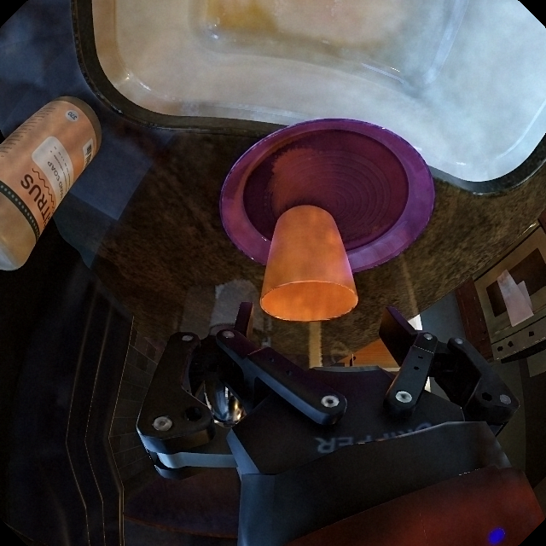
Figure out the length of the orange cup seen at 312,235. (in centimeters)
Estimated 10.5 cm.
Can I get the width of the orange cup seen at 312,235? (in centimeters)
Around 6.3 cm across.
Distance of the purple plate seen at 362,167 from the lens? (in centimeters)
It's about 17.9 cm away.
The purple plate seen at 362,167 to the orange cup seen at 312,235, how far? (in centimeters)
~6.9 cm
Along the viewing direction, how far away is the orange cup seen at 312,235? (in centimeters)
The camera is 18.7 cm from the orange cup seen at 312,235.
